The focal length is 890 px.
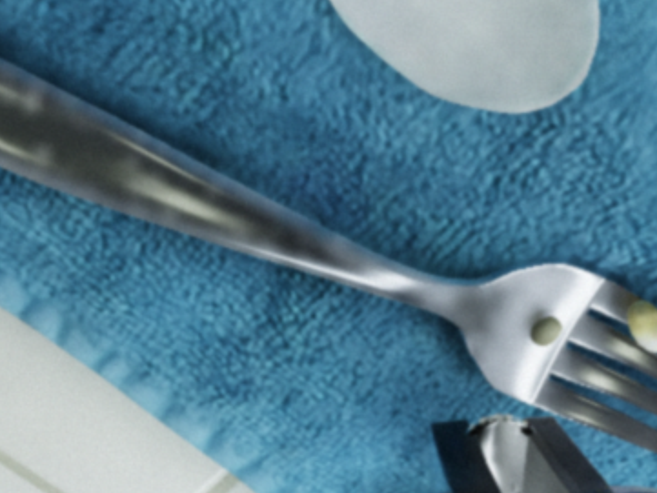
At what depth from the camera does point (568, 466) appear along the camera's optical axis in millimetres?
141

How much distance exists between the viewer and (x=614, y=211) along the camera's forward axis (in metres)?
0.164

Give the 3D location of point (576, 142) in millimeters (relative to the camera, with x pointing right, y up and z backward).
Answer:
(43, 18, -158)

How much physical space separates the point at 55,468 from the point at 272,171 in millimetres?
83

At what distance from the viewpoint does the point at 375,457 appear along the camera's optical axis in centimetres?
18.6

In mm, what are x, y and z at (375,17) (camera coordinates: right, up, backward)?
(8, 38, -152)

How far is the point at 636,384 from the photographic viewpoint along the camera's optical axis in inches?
6.87

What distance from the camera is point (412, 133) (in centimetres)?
16.1

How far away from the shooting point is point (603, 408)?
0.580 feet

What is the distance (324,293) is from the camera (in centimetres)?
16.7

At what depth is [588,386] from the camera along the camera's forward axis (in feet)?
0.582

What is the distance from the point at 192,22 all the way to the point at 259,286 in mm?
49

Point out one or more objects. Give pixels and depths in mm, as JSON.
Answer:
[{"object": "peanut", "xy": [656, 330], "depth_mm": 166}]
